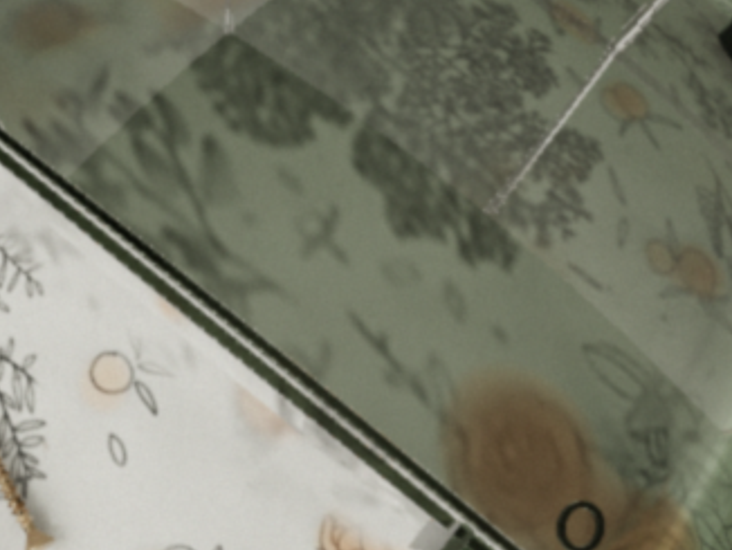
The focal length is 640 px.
Work out how far pixel (x=39, y=324) is from the camera's viewpoint.
[a] 11.3 centimetres [b] 3.1 centimetres [c] 1.6 centimetres [d] 5.9 centimetres
[a]
Pixel (x=326, y=544) — depth?
[a] 5.1 centimetres [b] 10.9 centimetres
[b]
I'm checking: the green clear compartment container at (x=481, y=138) further than 18 centimetres from the camera?
[a] No [b] Yes
[a]
For this image, determine the depth of pixel (x=248, y=447).
[a] 11.2 centimetres [b] 23.2 centimetres [c] 98.5 centimetres [d] 47.8 centimetres
[a]
is pixel (x=297, y=452) closer than 8.4 centimetres to the camera
[a] Yes [b] No
[b]
How far does pixel (x=97, y=340) lie from the point of view of this shot?
[a] 5.4 centimetres [b] 1.2 centimetres [c] 2.5 centimetres [d] 11.4 centimetres
[d]
